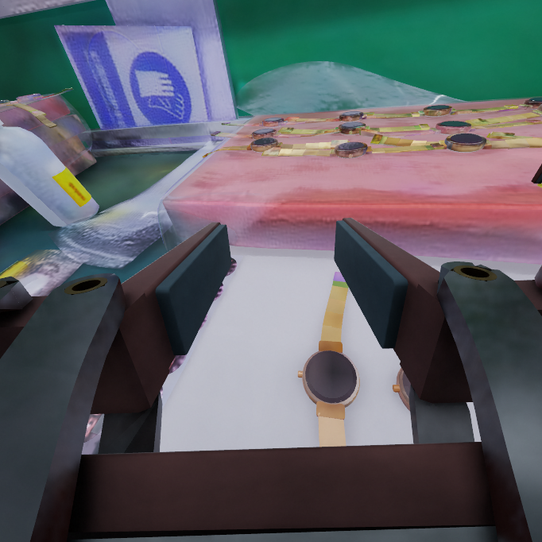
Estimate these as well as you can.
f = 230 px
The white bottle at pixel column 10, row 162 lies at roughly 309 millimeters from the camera.
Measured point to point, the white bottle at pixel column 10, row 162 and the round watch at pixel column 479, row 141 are 556 millimeters apart.
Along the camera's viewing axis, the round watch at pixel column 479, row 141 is 235 millimeters out.
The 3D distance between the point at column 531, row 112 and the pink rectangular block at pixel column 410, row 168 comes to 237 millimeters.
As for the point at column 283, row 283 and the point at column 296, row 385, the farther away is the point at column 283, row 283.
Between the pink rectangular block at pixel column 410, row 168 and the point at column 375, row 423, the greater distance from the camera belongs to the pink rectangular block at pixel column 410, row 168.
